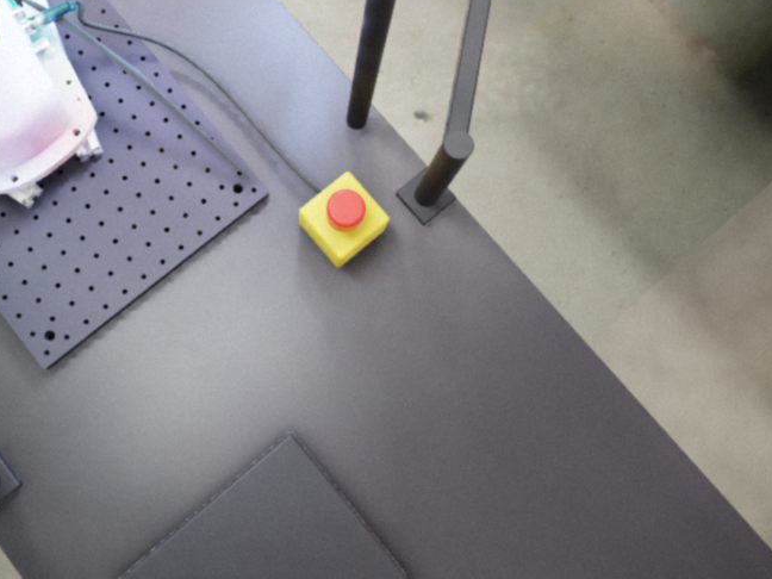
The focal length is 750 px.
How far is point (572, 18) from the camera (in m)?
1.779
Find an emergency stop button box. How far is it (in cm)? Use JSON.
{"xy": [350, 209], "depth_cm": 75.9}
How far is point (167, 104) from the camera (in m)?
0.813
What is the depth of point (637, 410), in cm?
80.8
